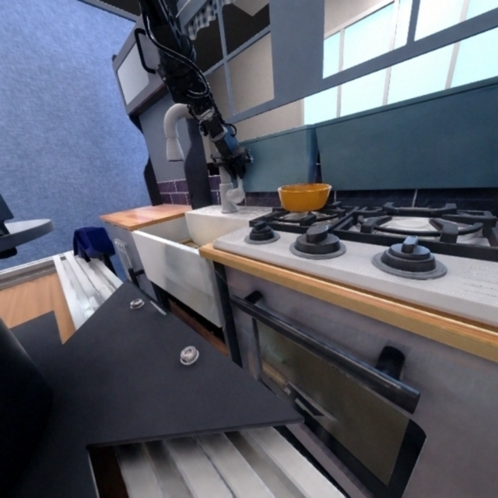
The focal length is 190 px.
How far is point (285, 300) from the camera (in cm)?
23.9
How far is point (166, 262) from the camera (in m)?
0.42
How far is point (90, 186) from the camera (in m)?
0.76
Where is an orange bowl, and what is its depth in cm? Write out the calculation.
Location: (295, 202)
Edge pixels: (280, 197), (327, 197)
Size in pixels = 327 - 280 = 47 px
Physical size: about 7.2 cm
Depth = focal length * physical size / size in pixels = 190 * 7.2 / 47 = 29.1 cm
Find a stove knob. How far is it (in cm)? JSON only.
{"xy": [318, 237], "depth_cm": 19.6}
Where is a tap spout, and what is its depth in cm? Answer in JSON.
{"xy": [173, 154], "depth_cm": 41.7}
